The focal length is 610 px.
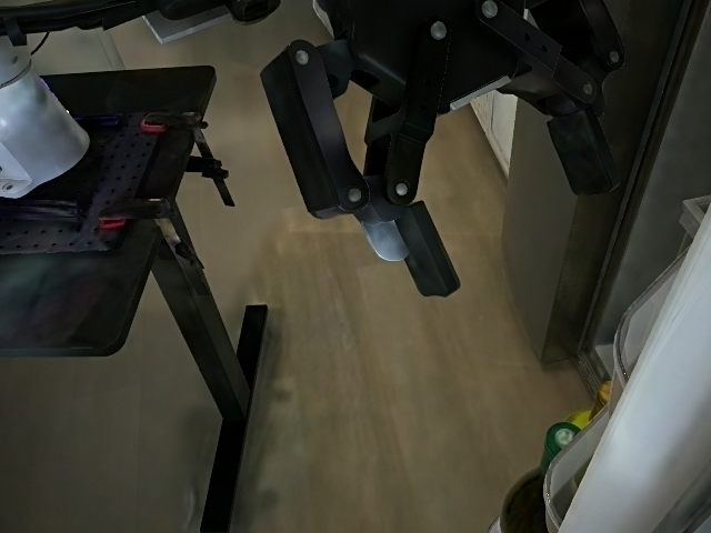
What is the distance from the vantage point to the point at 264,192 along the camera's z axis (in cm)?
211.9

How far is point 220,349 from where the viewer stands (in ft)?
4.192

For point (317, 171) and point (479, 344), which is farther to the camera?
point (479, 344)

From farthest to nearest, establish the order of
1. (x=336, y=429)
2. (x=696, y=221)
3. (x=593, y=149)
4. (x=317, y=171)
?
(x=336, y=429)
(x=696, y=221)
(x=593, y=149)
(x=317, y=171)

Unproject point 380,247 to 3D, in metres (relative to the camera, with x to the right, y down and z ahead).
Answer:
(0.009, -0.007, 0.229)

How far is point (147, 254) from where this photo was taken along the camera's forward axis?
0.815 meters

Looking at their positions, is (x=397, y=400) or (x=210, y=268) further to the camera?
(x=210, y=268)

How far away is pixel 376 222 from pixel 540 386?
1427mm

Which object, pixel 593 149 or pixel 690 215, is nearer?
pixel 593 149

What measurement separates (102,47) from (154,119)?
1144 millimetres

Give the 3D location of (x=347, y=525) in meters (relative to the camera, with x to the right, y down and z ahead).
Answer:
(-0.019, 0.577, 1.359)

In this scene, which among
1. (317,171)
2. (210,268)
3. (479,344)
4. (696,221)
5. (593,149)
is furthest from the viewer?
(210,268)

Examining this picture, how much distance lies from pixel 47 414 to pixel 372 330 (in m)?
0.894

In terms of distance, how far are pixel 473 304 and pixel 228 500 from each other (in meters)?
0.827

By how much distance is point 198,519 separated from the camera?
1400 millimetres

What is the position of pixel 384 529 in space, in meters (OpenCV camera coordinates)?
(0.065, 0.579, 1.347)

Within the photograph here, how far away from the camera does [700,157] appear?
3.404ft

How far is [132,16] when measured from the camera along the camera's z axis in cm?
26.3

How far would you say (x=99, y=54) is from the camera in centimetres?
192.1

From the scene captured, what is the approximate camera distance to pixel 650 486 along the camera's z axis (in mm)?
276

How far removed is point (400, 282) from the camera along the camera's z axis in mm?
1799

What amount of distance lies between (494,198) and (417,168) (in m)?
1.837

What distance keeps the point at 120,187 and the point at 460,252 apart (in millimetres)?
1172
